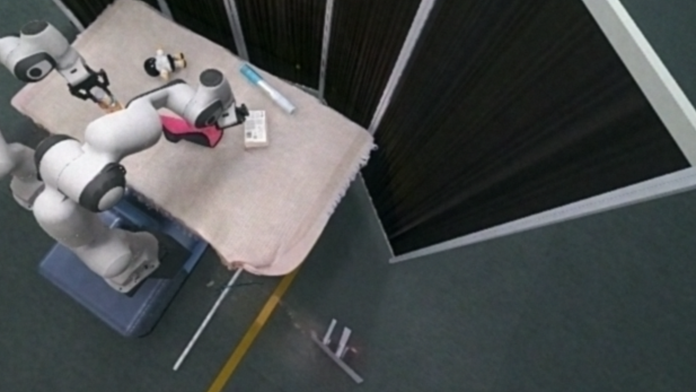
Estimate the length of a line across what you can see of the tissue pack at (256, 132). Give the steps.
Real size ≈ 14.8 cm
Opposite edges: (256, 110), (256, 146)
Size in pixels = 146 - 110 = 36 px
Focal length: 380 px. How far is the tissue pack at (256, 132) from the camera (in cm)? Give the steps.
Depth = focal length × real size / size in pixels = 380 × 14.8 / 36 = 156.2 cm
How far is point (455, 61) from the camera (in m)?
0.904
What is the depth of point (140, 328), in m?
1.701
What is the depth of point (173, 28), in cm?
175.6
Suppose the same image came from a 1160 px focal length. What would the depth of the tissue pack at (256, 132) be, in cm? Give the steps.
Depth = focal length × real size / size in pixels = 1160 × 14.8 / 36 = 476.9 cm
